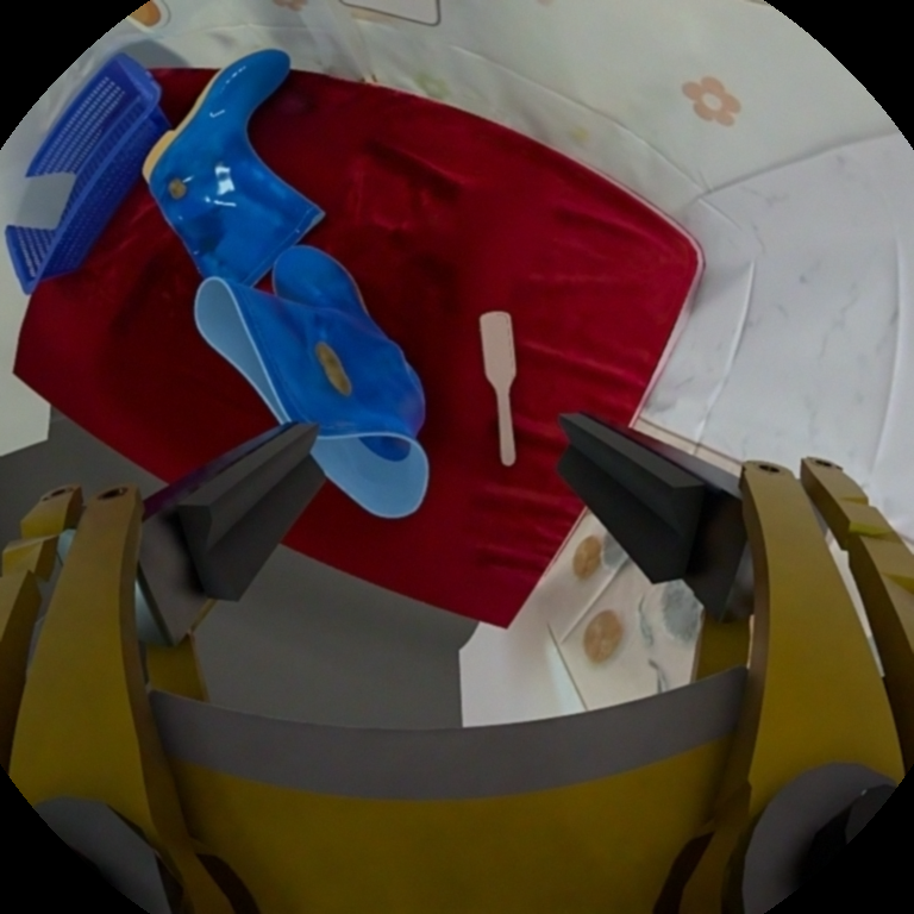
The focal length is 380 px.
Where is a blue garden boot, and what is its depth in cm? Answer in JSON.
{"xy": [288, 323], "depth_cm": 20.7}
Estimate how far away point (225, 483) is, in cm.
6.4
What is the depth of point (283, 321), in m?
0.20
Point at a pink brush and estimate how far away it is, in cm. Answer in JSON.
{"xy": [505, 369], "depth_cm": 40.3}
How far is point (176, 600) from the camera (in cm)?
5.0
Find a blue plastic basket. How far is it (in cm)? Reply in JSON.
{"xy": [85, 240], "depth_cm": 30.6}
